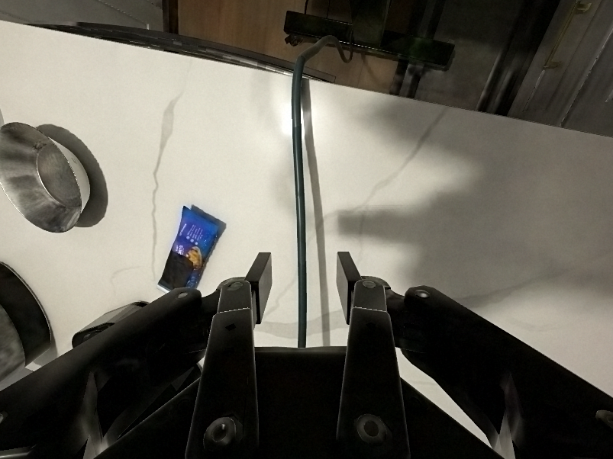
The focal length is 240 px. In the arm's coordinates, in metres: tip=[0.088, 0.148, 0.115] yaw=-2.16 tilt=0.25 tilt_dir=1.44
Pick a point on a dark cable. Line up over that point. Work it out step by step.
Dark cable: pixel (301, 204)
Going straight down, the gripper lands at: (328, 210)
Error right in the image ≈ -0.019 m
Error up in the image ≈ 0.016 m
Image right, in the arm's axes = (cos(yaw), sin(yaw)) = (cos(-2.16), sin(-2.16)) = (-0.556, -0.831)
Image up, in the arm's axes = (-sin(yaw), cos(yaw)) = (0.831, -0.556)
Move = error right × image right + error up × image up = -0.019 × (-0.556, -0.831) + 0.016 × (0.831, -0.556) = (0.024, 0.007) m
New position = tip + move = (0.088, 0.148) + (0.024, 0.007) = (0.112, 0.155) m
Length of the move = √(0.024² + 0.007²) = 0.025 m
Already lined up (within 0.02 m)? 0.025 ≥ 0.02, so no
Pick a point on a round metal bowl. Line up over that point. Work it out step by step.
Round metal bowl: pixel (22, 152)
Going straight down, the gripper lands at: (328, 210)
Error right in the image ≈ -0.389 m
Error up in the image ≈ 0.053 m
Image right, in the arm's axes = (cos(yaw), sin(yaw)) = (cos(-2.16), sin(-2.16)) = (-0.556, -0.831)
Image up, in the arm's axes = (-sin(yaw), cos(yaw)) = (0.831, -0.556)
Move = error right × image right + error up × image up = -0.389 × (-0.556, -0.831) + 0.053 × (0.831, -0.556) = (0.260, 0.294) m
New position = tip + move = (0.088, 0.148) + (0.260, 0.294) = (0.348, 0.442) m
Length of the move = √(0.260² + 0.294²) = 0.392 m
Already lined up (within 0.02 m)? 0.392 ≥ 0.02, so no
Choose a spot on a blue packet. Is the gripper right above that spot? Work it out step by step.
Blue packet: pixel (198, 242)
Going straight down, the gripper lands at: (328, 210)
Error right in the image ≈ -0.151 m
Error up in the image ≈ -0.046 m
Image right, in the arm's axes = (cos(yaw), sin(yaw)) = (cos(-2.16), sin(-2.16)) = (-0.556, -0.831)
Image up, in the arm's axes = (-sin(yaw), cos(yaw)) = (0.831, -0.556)
Move = error right × image right + error up × image up = -0.151 × (-0.556, -0.831) + (-0.046) × (0.831, -0.556) = (0.046, 0.151) m
New position = tip + move = (0.088, 0.148) + (0.046, 0.151) = (0.134, 0.299) m
Length of the move = √(0.046² + 0.151²) = 0.158 m
Lined up (within 0.02 m)? 0.158 ≥ 0.02, so no
